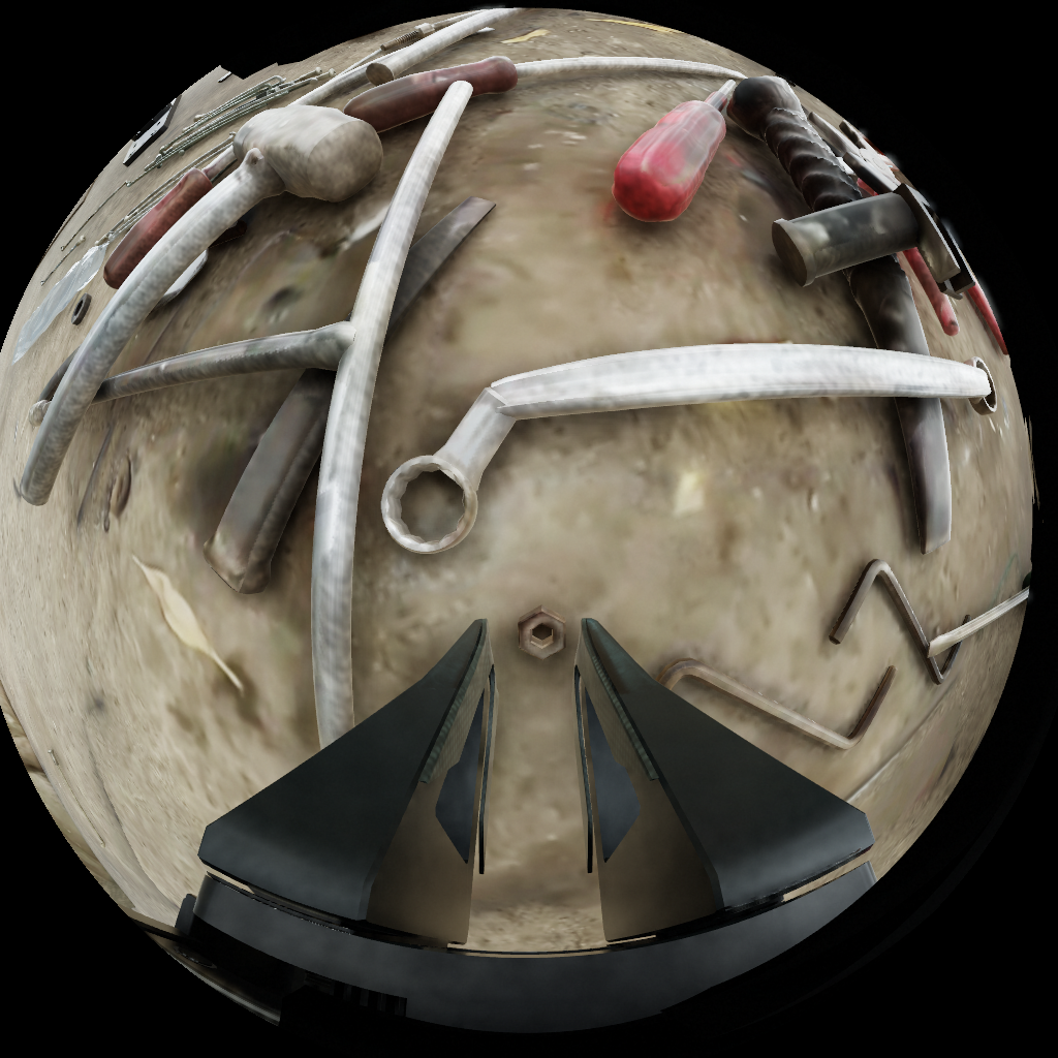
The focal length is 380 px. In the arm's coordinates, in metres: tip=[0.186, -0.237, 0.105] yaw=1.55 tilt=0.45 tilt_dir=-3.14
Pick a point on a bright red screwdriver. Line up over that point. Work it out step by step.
Bright red screwdriver: pixel (647, 167)
Spot straight below the gripper: (532, 632)
Error right in the picture ≈ 0.037 m
Error up in the picture ≈ 0.140 m
Picture right, in the arm's axes = (cos(yaw), sin(yaw)) = (cos(1.55), sin(1.55)) = (0.021, 1.000)
Picture up, in the arm's axes = (-sin(yaw), cos(yaw)) = (-1.000, 0.021)
Move = error right × picture right + error up × picture up = 0.037 × (0.021, 1.000) + 0.140 × (-1.000, 0.021) = (-0.139, 0.040) m
New position = tip + move = (0.186, -0.237) + (-0.139, 0.040) = (0.047, -0.197) m
Distance to move = √((-0.139)² + 0.040²) = 0.145 m
Lined up before moving (within 0.02 m)? 0.145 ≥ 0.02, so no
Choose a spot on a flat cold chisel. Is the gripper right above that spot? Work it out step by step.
Flat cold chisel: pixel (289, 469)
Spot straight below the gripper: (532, 632)
Error right in the picture ≈ -0.072 m
Error up in the picture ≈ 0.047 m
Picture right, in the arm's axes = (cos(yaw), sin(yaw)) = (cos(1.55), sin(1.55)) = (0.021, 1.000)
Picture up, in the arm's axes = (-sin(yaw), cos(yaw)) = (-1.000, 0.021)
Move = error right × picture right + error up × picture up = -0.072 × (0.021, 1.000) + 0.047 × (-1.000, 0.021) = (-0.049, -0.071) m
New position = tip + move = (0.186, -0.237) + (-0.049, -0.071) = (0.137, -0.308) m
Distance to move = √((-0.049)² + (-0.071)²) = 0.086 m
Lined up (within 0.02 m)? 0.086 ≥ 0.02, so no
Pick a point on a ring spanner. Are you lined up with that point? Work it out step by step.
Ring spanner: pixel (813, 367)
Spot straight below the gripper: (532, 632)
Error right in the picture ≈ 0.081 m
Error up in the picture ≈ 0.075 m
Picture right, in the arm's axes = (cos(yaw), sin(yaw)) = (cos(1.55), sin(1.55)) = (0.021, 1.000)
Picture up, in the arm's axes = (-sin(yaw), cos(yaw)) = (-1.000, 0.021)
Move = error right × picture right + error up × picture up = 0.081 × (0.021, 1.000) + 0.075 × (-1.000, 0.021) = (-0.073, 0.083) m
New position = tip + move = (0.186, -0.237) + (-0.073, 0.083) = (0.113, -0.154) m
Distance to move = √((-0.073)² + 0.083²) = 0.111 m
Lined up (within 0.02 m)? 0.111 ≥ 0.02, so no
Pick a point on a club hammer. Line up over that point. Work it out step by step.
Club hammer: pixel (328, 169)
Spot straight below the gripper: (532, 632)
Error right in the picture ≈ -0.074 m
Error up in the picture ≈ 0.163 m
Picture right, in the arm's axes = (cos(yaw), sin(yaw)) = (cos(1.55), sin(1.55)) = (0.021, 1.000)
Picture up, in the arm's axes = (-sin(yaw), cos(yaw)) = (-1.000, 0.021)
Move = error right × picture right + error up × picture up = -0.074 × (0.021, 1.000) + 0.163 × (-1.000, 0.021) = (-0.165, -0.071) m
New position = tip + move = (0.186, -0.237) + (-0.165, -0.071) = (0.021, -0.308) m
Distance to move = √((-0.165)² + (-0.071)²) = 0.180 m
Lined up before moving (within 0.02 m)? 0.180 ≥ 0.02, so no
